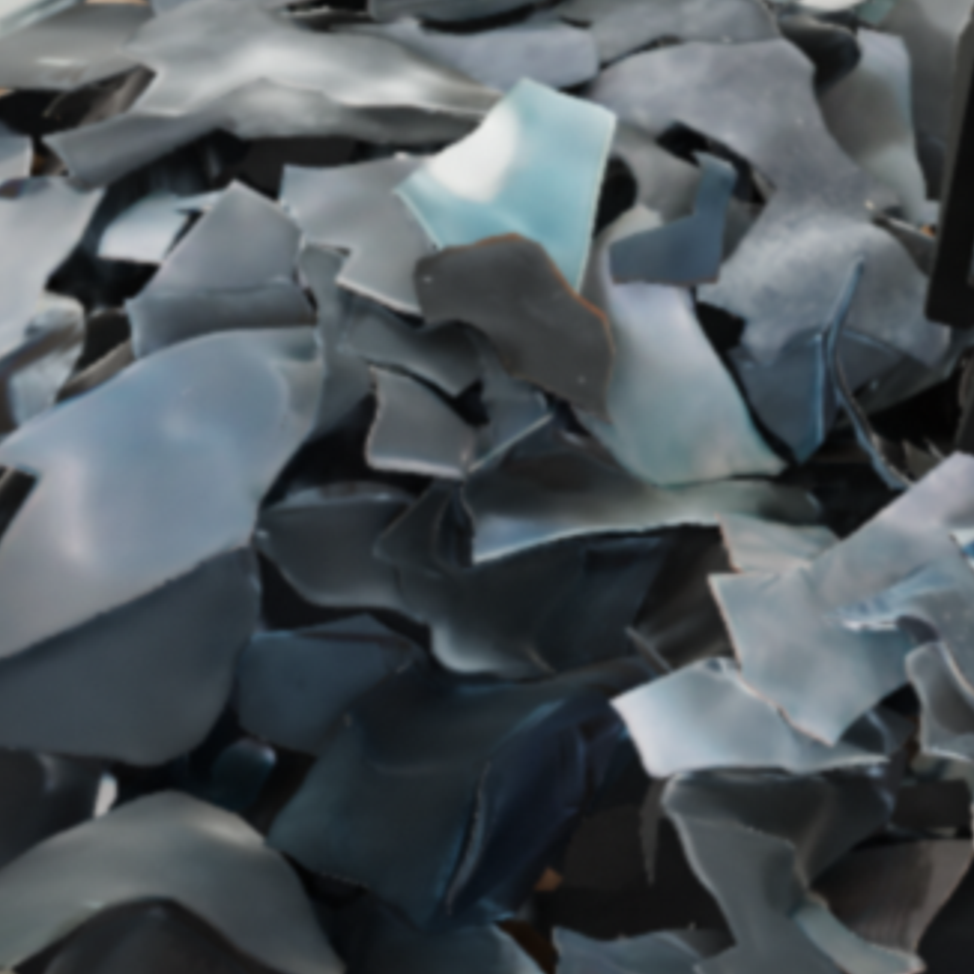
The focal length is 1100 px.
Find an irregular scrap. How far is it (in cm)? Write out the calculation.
Pixel: (473, 276)
Edge pixels: (433, 254), (614, 364)
Size in the image = √((614 − 433)² + (364 − 254)²) = 212 px
Physical size ≈ 6.8 cm
Depth = focal length × physical size ÷ size in the image = 1100 × 6.8 ÷ 212 = 35.3 cm
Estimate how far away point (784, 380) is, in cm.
38.0
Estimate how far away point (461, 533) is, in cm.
35.8
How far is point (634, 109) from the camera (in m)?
0.419
